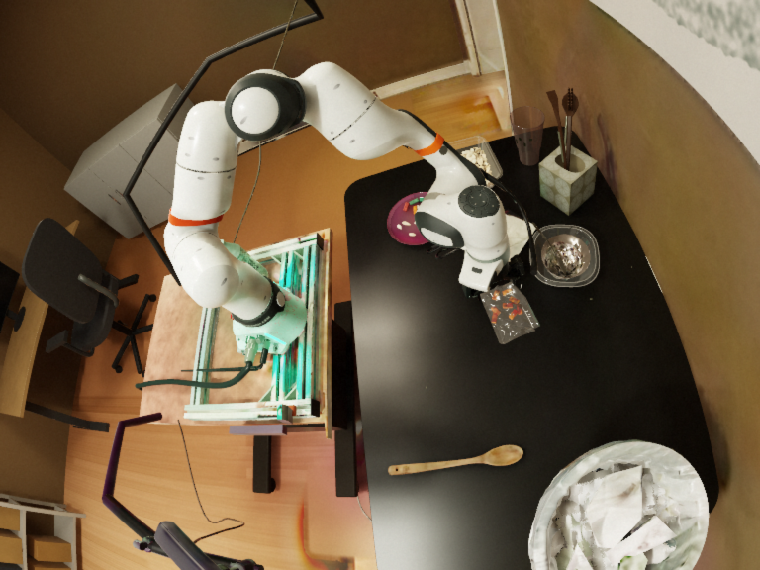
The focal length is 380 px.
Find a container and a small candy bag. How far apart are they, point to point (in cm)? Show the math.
Container: at (579, 257), depth: about 83.4 cm
Small candy bag: at (516, 311), depth: about 84.5 cm
Offset across the image: about 21.0 cm
Depth offset = 84.5 - 83.4 = 1.1 cm
Total distance = sqrt(offset across the image^2 + depth offset^2) = sqrt(21.0^2 + 1.1^2) = 21.0 cm
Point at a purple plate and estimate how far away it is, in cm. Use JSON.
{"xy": [396, 219], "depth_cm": 111.4}
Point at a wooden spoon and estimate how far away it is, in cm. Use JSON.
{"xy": [517, 453], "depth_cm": 72.2}
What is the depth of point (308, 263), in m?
1.048
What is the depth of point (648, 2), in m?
0.394
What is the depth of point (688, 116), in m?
0.473
